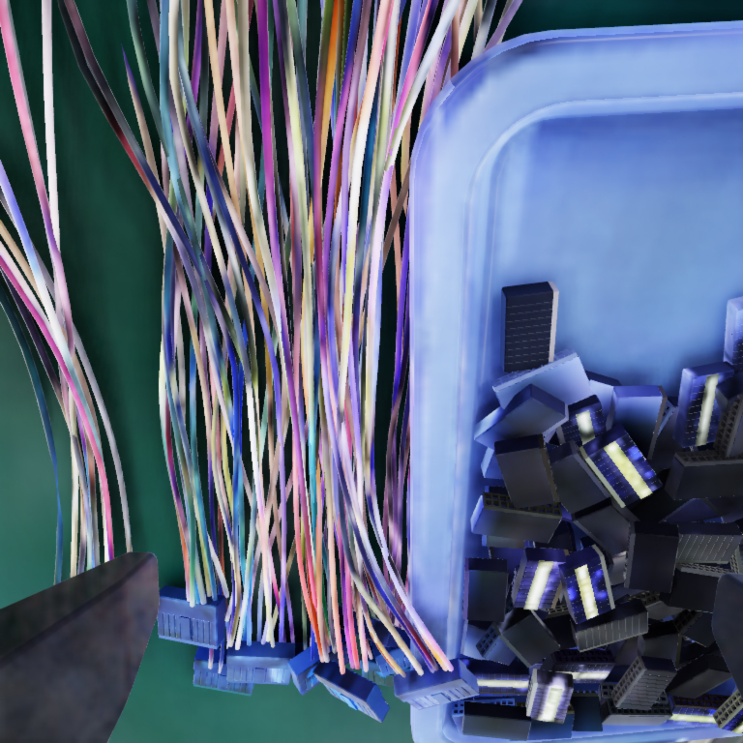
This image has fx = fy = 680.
the connector housing at pixel (x=647, y=695) forward offset from the jaw tips along the tool axis (millimetres) = 97
fingertips → the wire harness at pixel (x=367, y=694) (millimetres) = 114
Own-frame vertical end effector shift toward the connector housing at pixel (x=647, y=695) = down
the connector housing at pixel (x=647, y=695) lateral displacement from the jaws (millimetres; count left as positive) = -78
the spot at (x=348, y=100) up/down from approach axis (gripper frame) (millimetres; count up as positive) = 76
forward reach from the fingertips to the spot at (x=348, y=100) (millimetres) = 18
gripper nearer the spot at (x=136, y=549) vs the spot at (x=68, y=183) = spot at (x=68, y=183)
